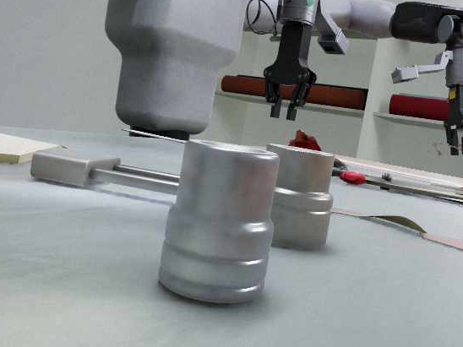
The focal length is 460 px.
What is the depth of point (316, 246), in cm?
21.7
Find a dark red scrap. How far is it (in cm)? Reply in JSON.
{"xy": [300, 137], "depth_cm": 77.1}
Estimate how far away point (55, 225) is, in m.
0.187
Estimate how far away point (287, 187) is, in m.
0.214
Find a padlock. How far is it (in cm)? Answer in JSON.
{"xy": [89, 166], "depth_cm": 27.0}
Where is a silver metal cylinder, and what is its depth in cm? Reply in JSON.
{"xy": [207, 239], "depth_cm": 13.3}
